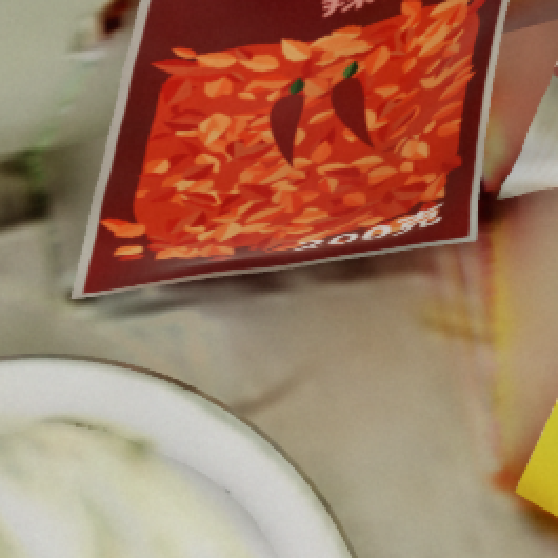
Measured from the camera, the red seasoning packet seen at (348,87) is 687 mm away.
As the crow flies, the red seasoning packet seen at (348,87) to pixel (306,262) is 81 mm.
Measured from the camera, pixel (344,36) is 668 mm away.
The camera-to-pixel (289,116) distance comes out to 690 mm.
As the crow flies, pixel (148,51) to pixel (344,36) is 51 mm.
